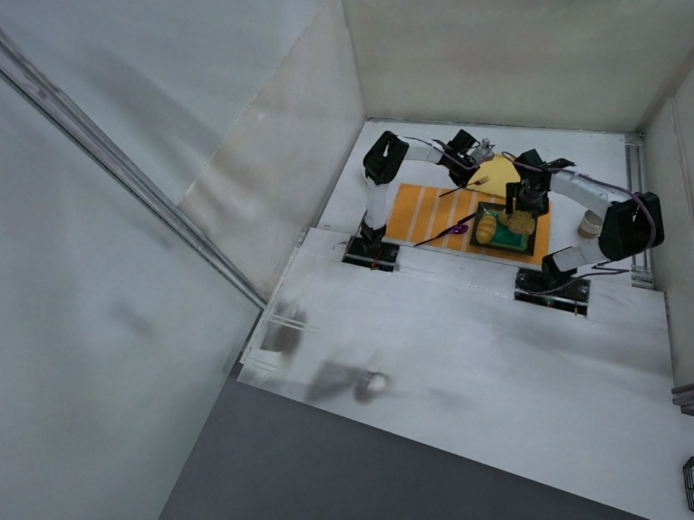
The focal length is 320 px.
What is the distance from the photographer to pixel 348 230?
1.32 m

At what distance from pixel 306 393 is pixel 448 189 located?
37.44 inches

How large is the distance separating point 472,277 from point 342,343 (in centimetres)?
50.0

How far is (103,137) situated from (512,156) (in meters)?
1.05

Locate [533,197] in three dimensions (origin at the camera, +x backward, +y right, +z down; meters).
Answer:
(-0.938, 0.545, -0.183)

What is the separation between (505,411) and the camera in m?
0.89

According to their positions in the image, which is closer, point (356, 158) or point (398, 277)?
point (398, 277)

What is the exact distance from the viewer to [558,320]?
0.98 meters

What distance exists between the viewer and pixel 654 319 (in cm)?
93.2

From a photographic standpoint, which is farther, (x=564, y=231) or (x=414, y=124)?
(x=414, y=124)

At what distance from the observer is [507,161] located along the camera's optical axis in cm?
133.7

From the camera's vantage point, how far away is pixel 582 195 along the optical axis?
2.443 ft

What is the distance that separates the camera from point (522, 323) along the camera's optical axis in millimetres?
997

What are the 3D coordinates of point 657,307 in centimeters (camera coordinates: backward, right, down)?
(-94.6, 91.5, 14.1)

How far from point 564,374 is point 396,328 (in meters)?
0.49

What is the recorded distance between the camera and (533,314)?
1005 millimetres

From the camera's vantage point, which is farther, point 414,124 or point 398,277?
point 414,124
